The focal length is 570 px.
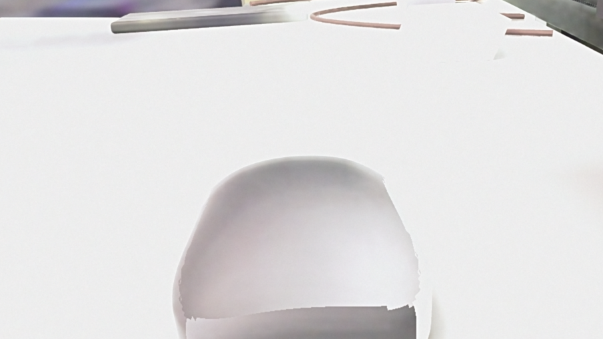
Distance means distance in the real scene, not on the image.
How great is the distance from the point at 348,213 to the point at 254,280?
0.026m

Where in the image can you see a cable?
[324, 12]

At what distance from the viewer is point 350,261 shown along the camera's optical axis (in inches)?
4.61

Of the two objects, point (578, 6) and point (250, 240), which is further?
point (578, 6)

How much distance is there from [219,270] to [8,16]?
627 millimetres

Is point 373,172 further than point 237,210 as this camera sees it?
Yes

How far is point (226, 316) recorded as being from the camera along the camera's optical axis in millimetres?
113

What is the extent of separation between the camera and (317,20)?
1.805 ft

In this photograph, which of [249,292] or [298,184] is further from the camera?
[298,184]

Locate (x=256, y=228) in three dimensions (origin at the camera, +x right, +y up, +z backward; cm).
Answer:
(-1.0, -1.3, -12.4)

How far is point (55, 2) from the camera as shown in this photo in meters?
0.619

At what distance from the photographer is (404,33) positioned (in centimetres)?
43.1

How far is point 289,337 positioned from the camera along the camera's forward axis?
112 millimetres

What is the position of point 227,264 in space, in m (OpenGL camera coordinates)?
(-0.015, -0.020, -0.119)

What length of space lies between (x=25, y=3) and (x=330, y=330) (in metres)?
0.631

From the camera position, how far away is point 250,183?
0.459 feet

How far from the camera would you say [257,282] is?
0.115 m

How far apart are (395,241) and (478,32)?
0.279 meters
